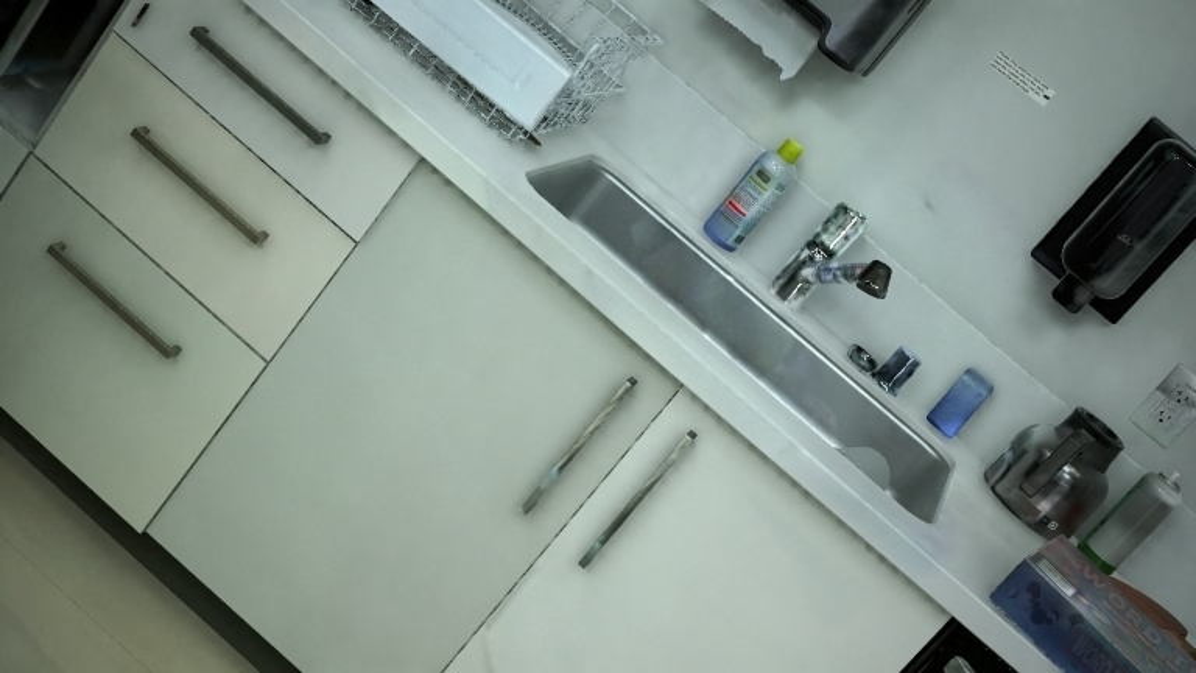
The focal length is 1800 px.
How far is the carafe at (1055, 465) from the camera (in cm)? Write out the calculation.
Real span ≈ 16.1 cm
Edge pixels: (1021, 431), (1099, 509)
Apparent span = sqrt((1099 - 1021)^2 + (509 - 431)^2) = 110 px
Depth = focal length * real span / apparent span = 1800 * 16.1 / 110 = 263.5 cm
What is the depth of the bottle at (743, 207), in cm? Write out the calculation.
Real span ≈ 20.0 cm
Edge pixels: (715, 242), (796, 143)
Apparent span = sqrt((796 - 715)^2 + (242 - 143)^2) = 128 px
Depth = focal length * real span / apparent span = 1800 * 20.0 / 128 = 281.2 cm
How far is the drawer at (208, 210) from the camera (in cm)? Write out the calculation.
Real span ≈ 45.4 cm
Edge pixels: (71, 92), (314, 302)
Apparent span = sqrt((314 - 71)^2 + (302 - 92)^2) = 321 px
Depth = focal length * real span / apparent span = 1800 * 45.4 / 321 = 254.6 cm
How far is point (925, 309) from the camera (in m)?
2.838
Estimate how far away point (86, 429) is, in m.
2.592
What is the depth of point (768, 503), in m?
2.340
